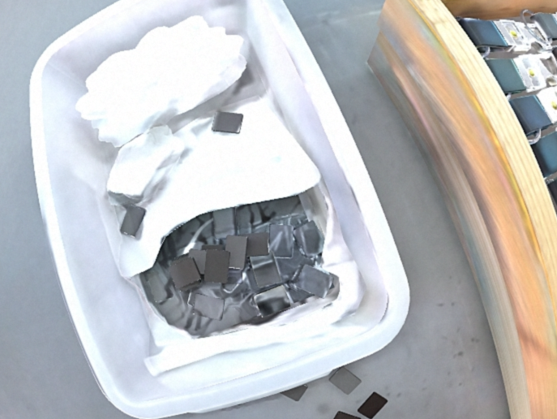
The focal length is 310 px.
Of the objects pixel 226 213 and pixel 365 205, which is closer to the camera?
pixel 365 205

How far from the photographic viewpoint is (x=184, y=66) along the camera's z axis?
0.157 m

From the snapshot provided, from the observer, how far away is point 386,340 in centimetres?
12.1

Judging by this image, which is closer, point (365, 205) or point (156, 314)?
point (365, 205)

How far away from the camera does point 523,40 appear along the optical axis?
0.439 feet

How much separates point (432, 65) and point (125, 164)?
0.181 m

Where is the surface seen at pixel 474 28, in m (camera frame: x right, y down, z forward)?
(0.109, -0.107, 0.132)

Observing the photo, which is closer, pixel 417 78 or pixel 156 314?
pixel 417 78

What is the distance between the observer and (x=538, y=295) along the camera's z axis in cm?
11.1

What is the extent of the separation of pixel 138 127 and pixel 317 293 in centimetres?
15.6

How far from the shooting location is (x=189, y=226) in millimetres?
183

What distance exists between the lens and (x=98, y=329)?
135mm

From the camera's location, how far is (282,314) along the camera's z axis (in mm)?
182

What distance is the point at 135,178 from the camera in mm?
176

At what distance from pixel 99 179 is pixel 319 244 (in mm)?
150

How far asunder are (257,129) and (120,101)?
0.087 meters

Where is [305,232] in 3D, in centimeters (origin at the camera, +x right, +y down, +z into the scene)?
(1.5, 1.3, 17.4)
